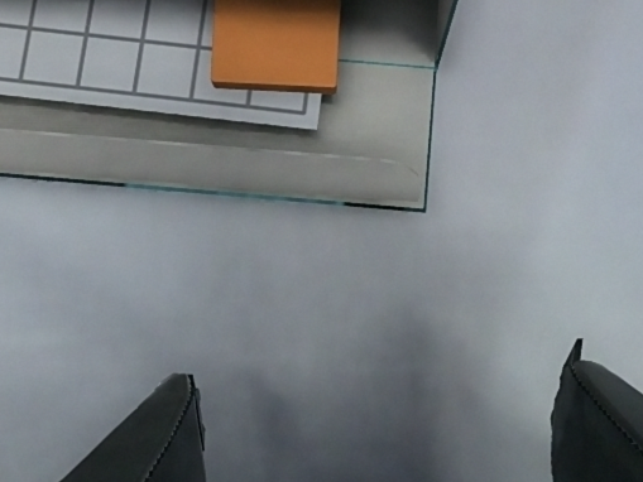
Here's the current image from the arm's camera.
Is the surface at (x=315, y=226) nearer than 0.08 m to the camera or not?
No.
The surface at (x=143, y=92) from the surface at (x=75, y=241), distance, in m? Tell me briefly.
It's about 0.034 m.
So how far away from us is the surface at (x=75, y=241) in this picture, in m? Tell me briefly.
That's 0.155 m.
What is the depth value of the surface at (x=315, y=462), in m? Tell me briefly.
Maybe 0.145 m.
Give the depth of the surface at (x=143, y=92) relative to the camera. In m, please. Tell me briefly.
Approximately 0.153 m.
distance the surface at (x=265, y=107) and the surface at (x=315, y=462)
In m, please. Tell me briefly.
roughly 0.074 m
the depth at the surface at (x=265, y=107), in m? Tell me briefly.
The depth is 0.152 m.
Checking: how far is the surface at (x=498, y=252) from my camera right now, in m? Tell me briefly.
Maybe 0.153 m.
